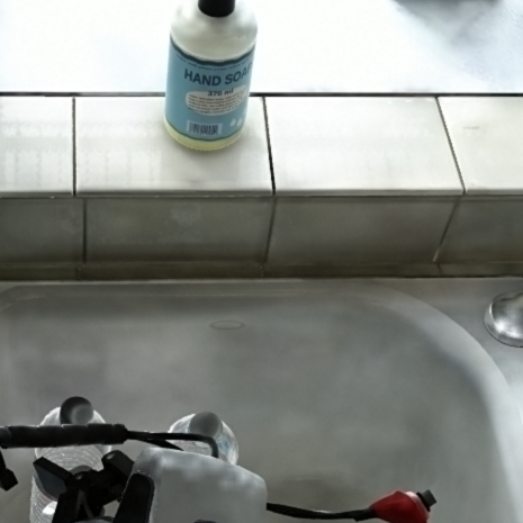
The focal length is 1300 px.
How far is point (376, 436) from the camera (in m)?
1.183
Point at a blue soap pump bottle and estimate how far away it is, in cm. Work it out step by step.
Location: (214, 78)
Edge pixels: (167, 68), (251, 75)
Size in pixels = sqrt((251 - 167)^2 + (75 - 68)^2) = 84 px
Real size: about 6.6 cm
Depth = focal length * real size / size in pixels = 1300 * 6.6 / 84 = 102.1 cm
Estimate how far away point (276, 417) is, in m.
1.180
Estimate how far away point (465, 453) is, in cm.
108.5
